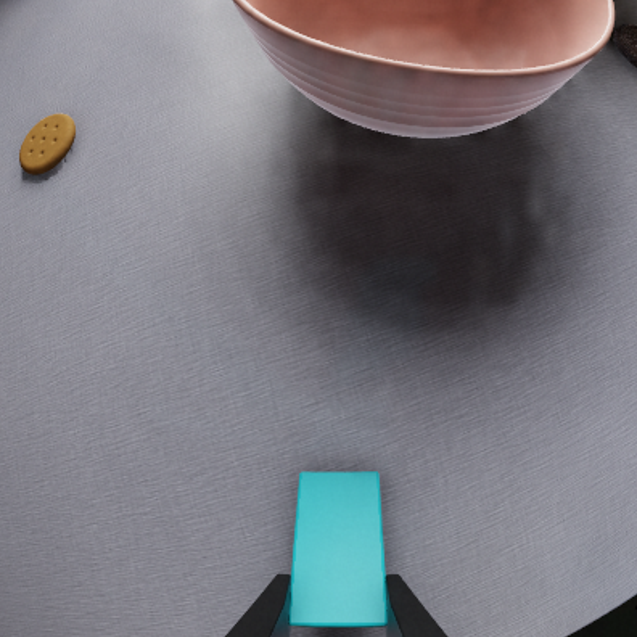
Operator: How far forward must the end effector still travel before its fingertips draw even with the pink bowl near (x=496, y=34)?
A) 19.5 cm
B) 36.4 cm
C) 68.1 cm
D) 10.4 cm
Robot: D
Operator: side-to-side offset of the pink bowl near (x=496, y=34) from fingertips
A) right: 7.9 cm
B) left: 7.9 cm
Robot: A
